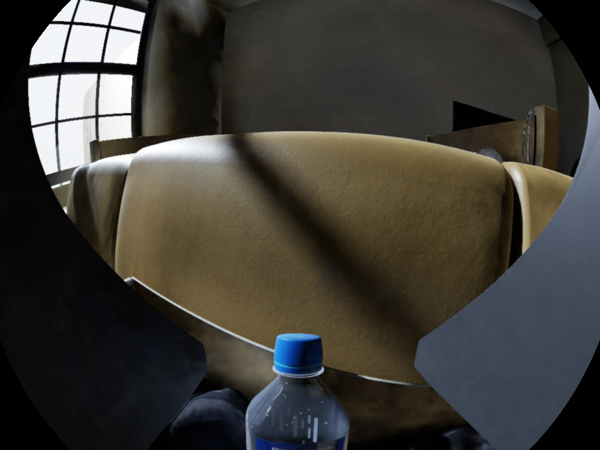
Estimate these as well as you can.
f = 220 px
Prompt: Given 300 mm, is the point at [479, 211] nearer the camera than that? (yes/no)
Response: Yes.

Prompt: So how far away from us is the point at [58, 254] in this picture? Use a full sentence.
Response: The range from the camera to the point at [58, 254] is 1.8 cm.

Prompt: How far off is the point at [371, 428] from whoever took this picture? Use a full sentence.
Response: The point at [371, 428] has a depth from the camera of 13.2 cm.

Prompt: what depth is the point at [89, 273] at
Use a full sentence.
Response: Measured from the camera, the point at [89, 273] is 2.4 cm away.

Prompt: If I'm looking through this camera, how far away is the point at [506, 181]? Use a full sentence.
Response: The point at [506, 181] appears at a camera distance of 14.6 cm.

